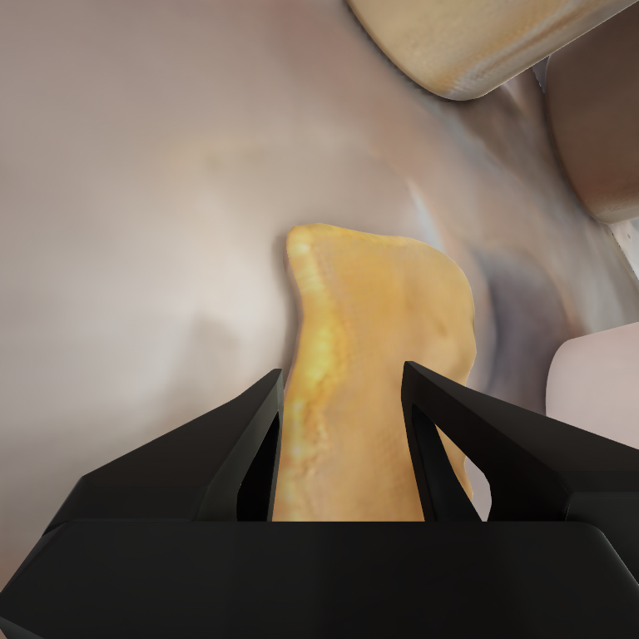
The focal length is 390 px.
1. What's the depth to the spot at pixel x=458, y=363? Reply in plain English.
The depth of the spot at pixel x=458, y=363 is 20.6 cm.
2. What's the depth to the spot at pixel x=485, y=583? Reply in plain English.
The depth of the spot at pixel x=485, y=583 is 4.2 cm.
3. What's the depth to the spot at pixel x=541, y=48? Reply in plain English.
The depth of the spot at pixel x=541, y=48 is 22.4 cm.
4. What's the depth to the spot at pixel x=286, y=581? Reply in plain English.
The depth of the spot at pixel x=286, y=581 is 4.3 cm.
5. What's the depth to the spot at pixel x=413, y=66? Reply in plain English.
The depth of the spot at pixel x=413, y=66 is 23.4 cm.
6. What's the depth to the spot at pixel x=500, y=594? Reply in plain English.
The depth of the spot at pixel x=500, y=594 is 4.1 cm.
